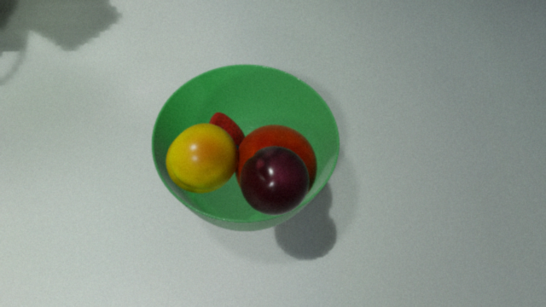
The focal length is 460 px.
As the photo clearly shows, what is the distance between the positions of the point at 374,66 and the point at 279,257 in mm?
254

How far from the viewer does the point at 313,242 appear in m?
0.42

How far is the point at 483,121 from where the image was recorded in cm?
49.7

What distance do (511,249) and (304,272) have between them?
19.2 cm

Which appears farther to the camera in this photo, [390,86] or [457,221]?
[390,86]

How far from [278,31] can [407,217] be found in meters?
0.27

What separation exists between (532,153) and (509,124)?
4.0 centimetres

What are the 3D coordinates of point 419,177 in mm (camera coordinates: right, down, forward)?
(145, 24, 458)

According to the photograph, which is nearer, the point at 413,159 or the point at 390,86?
the point at 413,159

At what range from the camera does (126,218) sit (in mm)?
423

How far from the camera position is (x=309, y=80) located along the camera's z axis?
0.52 m

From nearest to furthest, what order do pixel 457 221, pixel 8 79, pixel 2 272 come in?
pixel 2 272
pixel 457 221
pixel 8 79

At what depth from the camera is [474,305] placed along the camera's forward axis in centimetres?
39.5

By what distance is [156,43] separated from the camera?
53.5 cm

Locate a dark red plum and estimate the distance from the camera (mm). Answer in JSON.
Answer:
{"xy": [275, 194], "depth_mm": 322}

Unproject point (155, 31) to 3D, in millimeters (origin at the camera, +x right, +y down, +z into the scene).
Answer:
(-138, -143, 545)

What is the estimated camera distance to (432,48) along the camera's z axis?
1.805 feet

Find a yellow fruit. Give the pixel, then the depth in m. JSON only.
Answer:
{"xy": [192, 161], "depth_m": 0.354}

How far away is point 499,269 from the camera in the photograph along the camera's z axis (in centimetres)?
41.3
